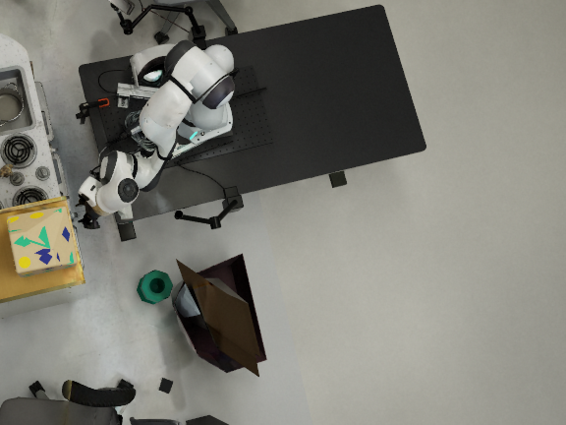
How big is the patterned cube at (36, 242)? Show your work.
Physical size ≈ 18.7 cm
Endpoints: (11, 247), (72, 235)
Size in the image = √((72 - 11)² + (247 - 235)²) = 62 px
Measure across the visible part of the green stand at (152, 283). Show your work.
Physical size ≈ 12.7 cm
Endpoints: (147, 273), (161, 300)
Size in the image = √((161 - 147)² + (300 - 273)²) = 30 px
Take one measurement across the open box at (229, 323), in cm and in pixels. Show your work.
Physical size ≈ 45.0 cm
Endpoints: (178, 268), (260, 356)
Size in the image = √((260 - 178)² + (356 - 268)²) = 120 px
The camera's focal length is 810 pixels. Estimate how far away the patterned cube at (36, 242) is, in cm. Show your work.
Depth = focal length · physical size / size in the image = 810 · 18.7 / 62 = 244.3 cm
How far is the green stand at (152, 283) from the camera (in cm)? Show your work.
Depth = focal length · physical size / size in the image = 810 · 12.7 / 30 = 342.9 cm
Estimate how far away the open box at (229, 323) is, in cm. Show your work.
Depth = focal length · physical size / size in the image = 810 · 45.0 / 120 = 303.8 cm
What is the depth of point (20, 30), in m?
3.65
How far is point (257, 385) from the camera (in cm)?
356.4
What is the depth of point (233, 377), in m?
3.55
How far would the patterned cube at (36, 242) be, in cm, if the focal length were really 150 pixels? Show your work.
Depth = focal length · physical size / size in the image = 150 · 18.7 / 62 = 45.2 cm
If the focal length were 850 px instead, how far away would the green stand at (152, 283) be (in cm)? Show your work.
Depth = focal length · physical size / size in the image = 850 · 12.7 / 30 = 359.8 cm
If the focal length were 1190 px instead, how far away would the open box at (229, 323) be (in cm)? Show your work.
Depth = focal length · physical size / size in the image = 1190 · 45.0 / 120 = 446.2 cm
